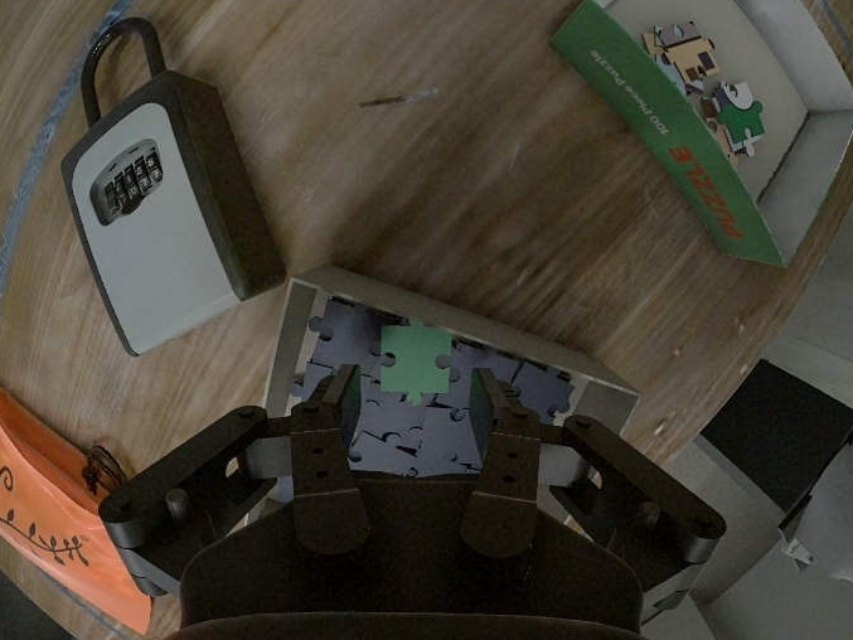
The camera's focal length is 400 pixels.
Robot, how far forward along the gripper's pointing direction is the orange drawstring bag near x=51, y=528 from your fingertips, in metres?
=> About 0.006 metres.
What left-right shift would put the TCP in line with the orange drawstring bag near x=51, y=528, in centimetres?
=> For the orange drawstring bag near x=51, y=528: 30.8 centimetres left.
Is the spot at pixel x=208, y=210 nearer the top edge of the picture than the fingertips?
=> Yes.
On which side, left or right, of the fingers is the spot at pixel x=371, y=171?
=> For the spot at pixel x=371, y=171, it's left.
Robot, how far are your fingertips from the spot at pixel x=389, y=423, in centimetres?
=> About 5.0 centimetres from the spot at pixel x=389, y=423.
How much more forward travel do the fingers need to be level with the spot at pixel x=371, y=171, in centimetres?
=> That'd be 4.8 centimetres.
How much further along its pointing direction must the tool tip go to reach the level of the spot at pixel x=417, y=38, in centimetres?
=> 4.9 centimetres.
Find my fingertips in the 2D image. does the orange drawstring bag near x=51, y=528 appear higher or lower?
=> The orange drawstring bag near x=51, y=528 is lower in the 2D image.
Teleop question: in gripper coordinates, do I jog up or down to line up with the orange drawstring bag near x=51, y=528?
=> For pointing at the orange drawstring bag near x=51, y=528, the required vertical shift in the gripper's frame is down.
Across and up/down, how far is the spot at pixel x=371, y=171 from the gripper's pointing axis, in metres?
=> To line the gripper up with the spot at pixel x=371, y=171 in its own frame, it should move 0.021 metres left and 0.089 metres up.
